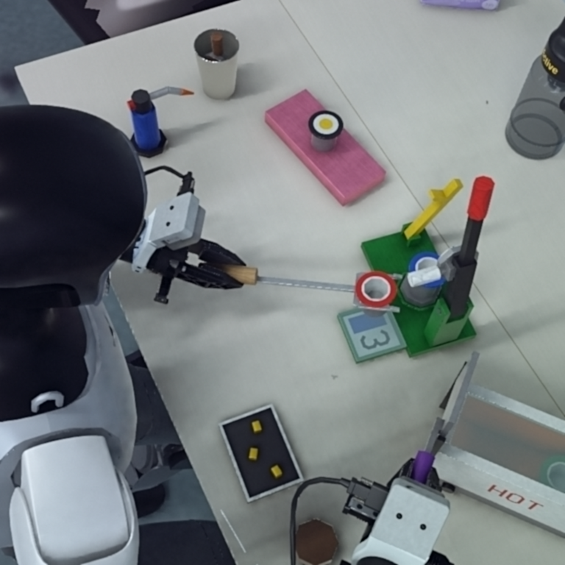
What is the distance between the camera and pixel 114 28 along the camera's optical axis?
1.63m

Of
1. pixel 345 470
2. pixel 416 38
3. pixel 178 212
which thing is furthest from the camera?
pixel 416 38

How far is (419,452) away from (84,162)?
44.7 cm

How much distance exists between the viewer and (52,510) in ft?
1.78

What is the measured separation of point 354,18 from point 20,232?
0.88 metres

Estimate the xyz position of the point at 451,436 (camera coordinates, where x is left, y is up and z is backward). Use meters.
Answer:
(-0.168, -0.153, -0.817)

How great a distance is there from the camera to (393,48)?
1183 millimetres

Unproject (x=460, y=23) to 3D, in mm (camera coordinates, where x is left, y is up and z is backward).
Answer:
(-264, 383, -1212)

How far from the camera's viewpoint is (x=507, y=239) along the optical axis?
40.84 inches

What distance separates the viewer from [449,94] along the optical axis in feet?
3.76

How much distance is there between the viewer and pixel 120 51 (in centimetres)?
116.3

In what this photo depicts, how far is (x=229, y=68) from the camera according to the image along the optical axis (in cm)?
107.3

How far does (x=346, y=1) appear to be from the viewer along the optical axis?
1225mm

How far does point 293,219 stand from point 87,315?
1.476ft

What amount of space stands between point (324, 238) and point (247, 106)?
0.762 ft

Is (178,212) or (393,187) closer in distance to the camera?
(178,212)

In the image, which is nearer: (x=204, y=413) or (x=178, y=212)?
(x=178, y=212)
